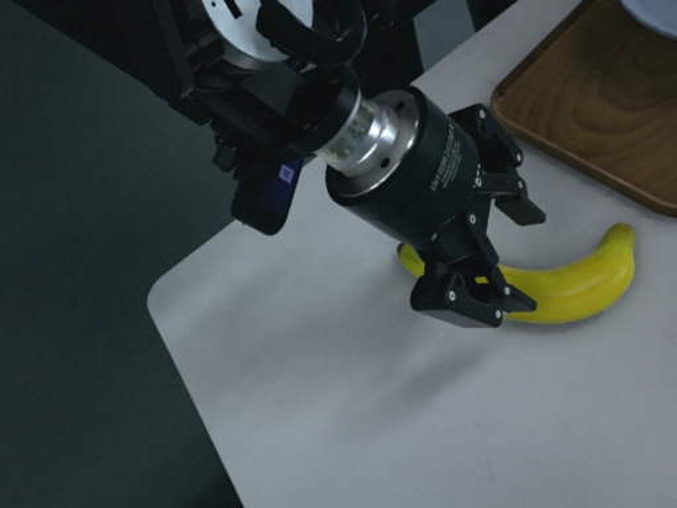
<question>I need to know: is the spot at (573, 312) over 90cm from the camera? Return a boolean.</question>
<answer>false</answer>
<question>I need to know: is the spot at (54, 421) over 300cm from the camera? Return a boolean.</question>
<answer>false</answer>
<question>I need to know: is the spot at (236, 496) over 200cm from the camera? Return a boolean.</question>
<answer>false</answer>
